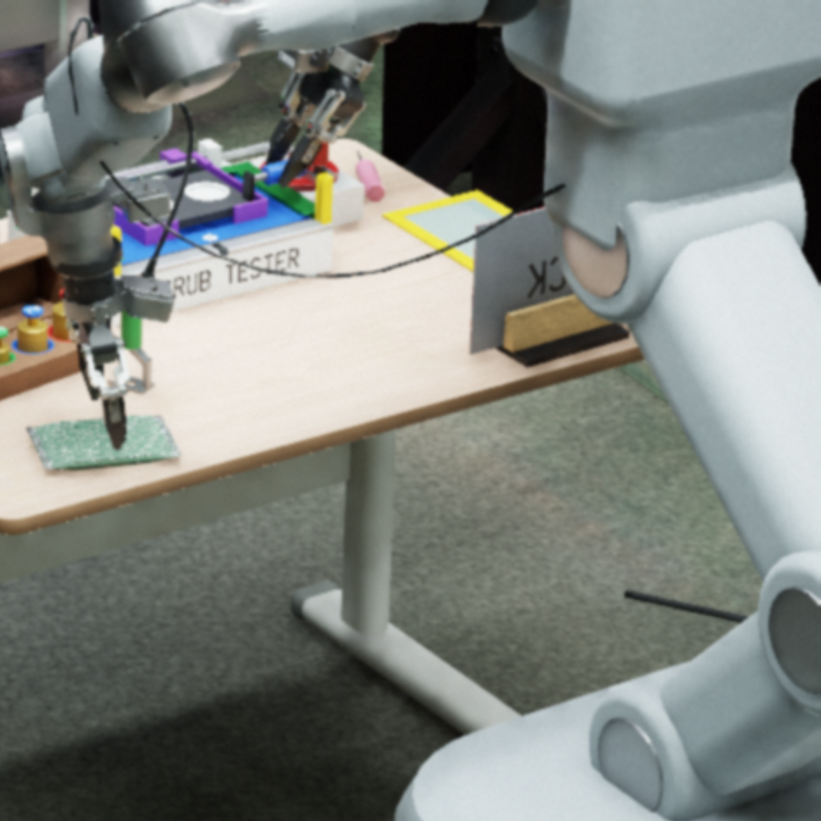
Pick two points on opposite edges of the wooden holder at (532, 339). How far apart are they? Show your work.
Physical span ≈ 5.7 cm
Edge pixels: (550, 301), (566, 355)
Apparent span = √((566 − 550)² + (355 − 301)²) = 56 px
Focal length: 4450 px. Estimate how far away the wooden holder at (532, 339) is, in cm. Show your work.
Depth = focal length × physical span / apparent span = 4450 × 5.7 / 56 = 452.9 cm
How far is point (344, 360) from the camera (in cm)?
444.9
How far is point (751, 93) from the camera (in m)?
4.062
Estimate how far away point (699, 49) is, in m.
3.991
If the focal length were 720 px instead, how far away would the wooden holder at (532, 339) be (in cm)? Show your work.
Depth = focal length × physical span / apparent span = 720 × 5.7 / 56 = 73.3 cm
